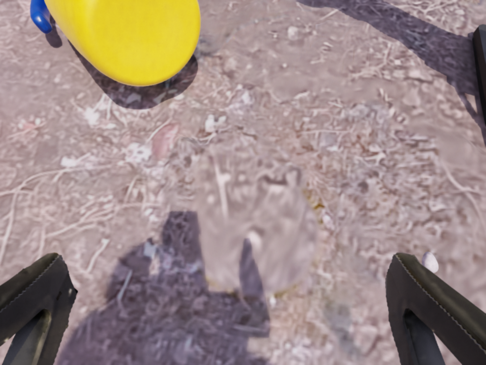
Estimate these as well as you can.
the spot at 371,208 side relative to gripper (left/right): Right
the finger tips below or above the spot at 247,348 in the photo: Above
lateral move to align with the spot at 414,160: Right 7.3 in
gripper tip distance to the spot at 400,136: 13.7 in
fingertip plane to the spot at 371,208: 7.7 in
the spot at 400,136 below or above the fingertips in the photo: Above
